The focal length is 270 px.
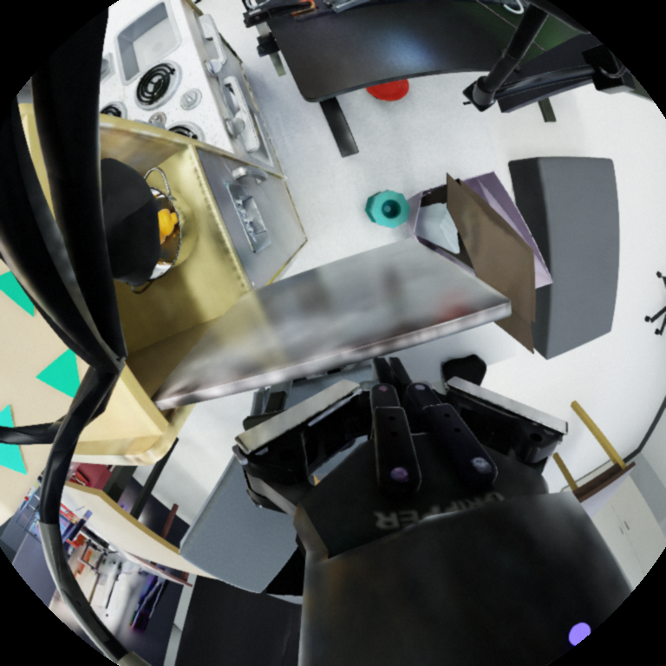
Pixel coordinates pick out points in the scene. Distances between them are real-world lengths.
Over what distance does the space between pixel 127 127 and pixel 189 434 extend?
1909mm

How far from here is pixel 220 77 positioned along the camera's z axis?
16.87 inches

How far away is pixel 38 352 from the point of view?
3.46 inches

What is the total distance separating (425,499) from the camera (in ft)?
0.21

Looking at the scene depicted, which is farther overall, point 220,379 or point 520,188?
point 520,188

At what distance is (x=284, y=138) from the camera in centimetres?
86.7

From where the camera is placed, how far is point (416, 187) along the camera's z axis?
0.94 metres

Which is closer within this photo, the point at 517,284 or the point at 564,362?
the point at 517,284

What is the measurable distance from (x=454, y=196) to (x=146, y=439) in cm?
63.0

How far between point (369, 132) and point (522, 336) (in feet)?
2.94

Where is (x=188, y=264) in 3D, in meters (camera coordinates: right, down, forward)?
(-0.215, -0.103, 0.359)

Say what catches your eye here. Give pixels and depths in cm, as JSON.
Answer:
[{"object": "green stand", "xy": [376, 209], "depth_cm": 80.6}, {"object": "freezer door", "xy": [305, 333], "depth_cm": 17.5}, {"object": "open carton", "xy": [505, 263], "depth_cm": 54.3}]

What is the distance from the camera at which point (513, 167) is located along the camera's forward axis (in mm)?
816

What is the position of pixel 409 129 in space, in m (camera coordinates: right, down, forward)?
(0.301, -0.798, 0.835)

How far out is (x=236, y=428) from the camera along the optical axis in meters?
1.56

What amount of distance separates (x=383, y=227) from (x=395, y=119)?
46.3 centimetres

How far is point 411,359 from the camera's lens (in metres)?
1.30

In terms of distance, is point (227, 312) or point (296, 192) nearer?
point (227, 312)
